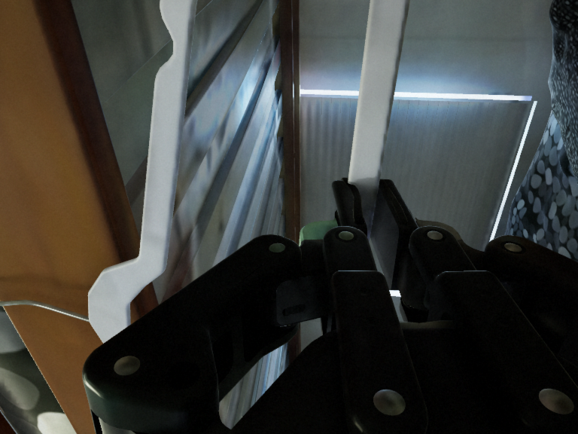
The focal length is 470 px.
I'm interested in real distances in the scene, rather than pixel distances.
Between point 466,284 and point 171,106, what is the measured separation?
0.369 ft

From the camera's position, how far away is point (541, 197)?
46.40 inches

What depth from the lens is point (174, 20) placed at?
14.1cm

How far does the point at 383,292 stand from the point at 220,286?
35mm

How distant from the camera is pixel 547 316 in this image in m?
0.120

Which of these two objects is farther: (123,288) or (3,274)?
(3,274)

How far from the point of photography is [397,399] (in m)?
0.070

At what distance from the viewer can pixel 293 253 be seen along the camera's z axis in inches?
4.53

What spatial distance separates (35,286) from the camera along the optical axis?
28.5 cm

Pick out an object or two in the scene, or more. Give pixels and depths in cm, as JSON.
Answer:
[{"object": "white clothes hanger", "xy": [115, 283], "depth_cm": 23.6}]

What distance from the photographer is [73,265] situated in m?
0.270

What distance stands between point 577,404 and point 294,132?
129.7 cm

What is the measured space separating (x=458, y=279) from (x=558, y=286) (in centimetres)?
2.8

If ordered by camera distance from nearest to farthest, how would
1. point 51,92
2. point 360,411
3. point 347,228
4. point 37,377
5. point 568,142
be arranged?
1. point 360,411
2. point 347,228
3. point 51,92
4. point 37,377
5. point 568,142

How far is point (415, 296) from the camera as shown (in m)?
0.128

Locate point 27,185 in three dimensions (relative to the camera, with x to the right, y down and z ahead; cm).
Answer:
(-13.2, -1.6, 23.7)

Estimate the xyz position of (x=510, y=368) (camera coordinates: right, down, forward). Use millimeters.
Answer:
(37, 25, 77)

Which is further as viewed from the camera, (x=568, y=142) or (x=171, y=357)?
(x=568, y=142)
